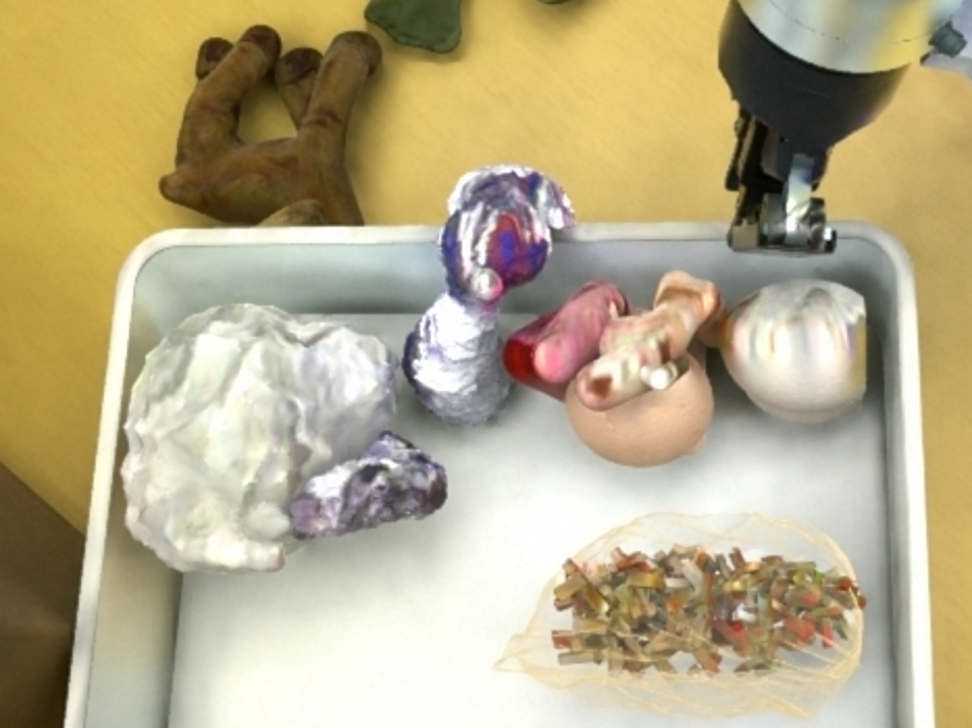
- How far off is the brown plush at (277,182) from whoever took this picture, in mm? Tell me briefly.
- Estimated at 892 millimeters.
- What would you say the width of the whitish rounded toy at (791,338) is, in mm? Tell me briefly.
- Best guess: 67 millimeters.
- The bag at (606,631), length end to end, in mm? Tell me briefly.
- About 141 millimeters, I think.
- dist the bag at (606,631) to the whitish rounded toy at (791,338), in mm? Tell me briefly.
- Best guess: 153 millimeters.
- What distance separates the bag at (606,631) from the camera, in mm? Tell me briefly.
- 657 millimeters, roughly.
